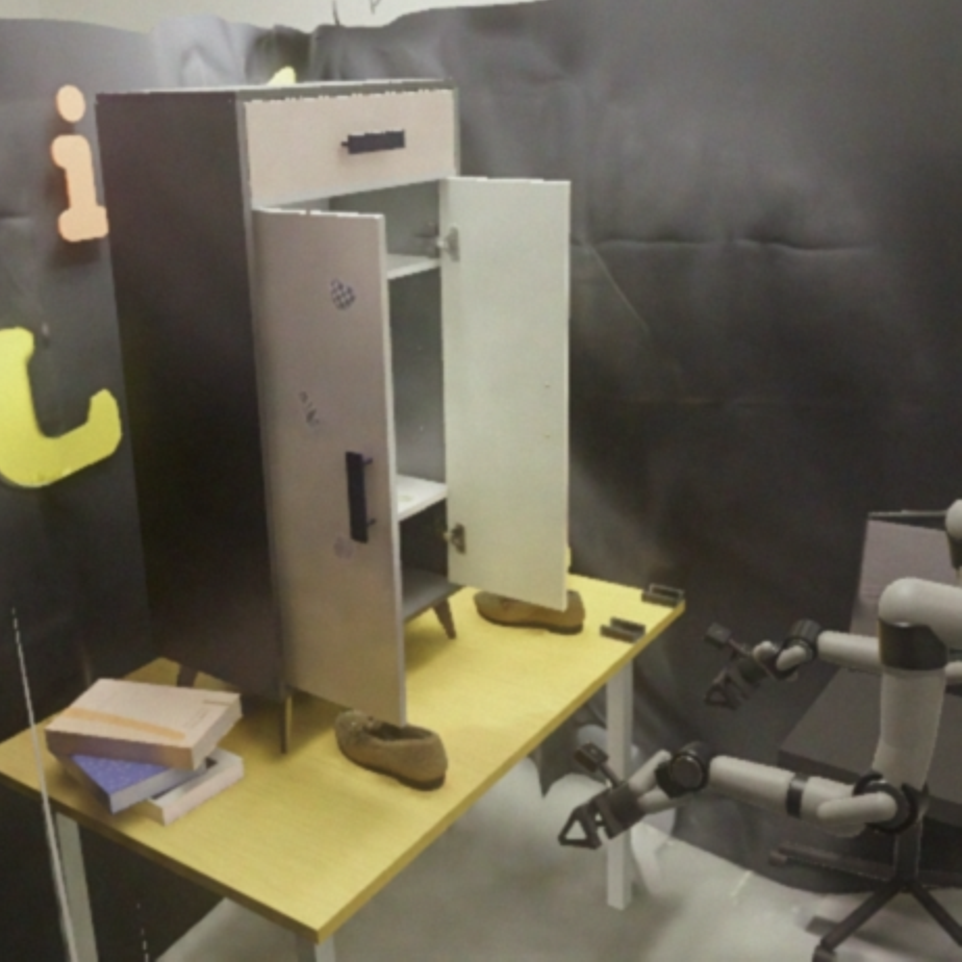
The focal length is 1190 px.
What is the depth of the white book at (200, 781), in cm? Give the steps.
Actual span ≈ 17.3 cm
Endpoints: (150, 818), (238, 755)
Apparent span = √((238 − 150)² + (818 − 755)²) = 108 px
Distance from the camera = focal length × actual span / apparent span = 1190 × 17.3 / 108 = 190.6 cm
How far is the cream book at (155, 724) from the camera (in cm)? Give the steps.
Actual span ≈ 28.1 cm
Endpoints: (60, 714), (226, 733)
Apparent span = √((226 − 60)² + (733 − 714)²) = 167 px
Distance from the camera = focal length × actual span / apparent span = 1190 × 28.1 / 167 = 200.2 cm
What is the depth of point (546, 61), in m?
2.851
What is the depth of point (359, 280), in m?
1.677
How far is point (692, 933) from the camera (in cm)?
262.9
